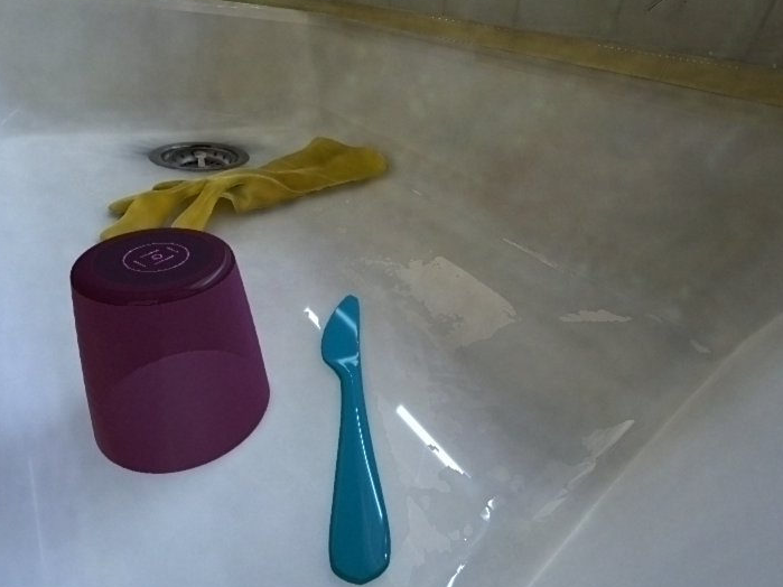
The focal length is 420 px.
Camera-to-blue plastic knife seen at [339, 348] range? Reply in plain English. -> Its depth is about 24.9 cm.
Could you estimate how far the yellow glove seen at [282, 176] is from the camera? Reply in plain English. -> Looks like 44.5 cm.
What's the end-to-end length of the purple cup seen at [168, 379]? Reply in plain English. -> That's around 10.2 cm.
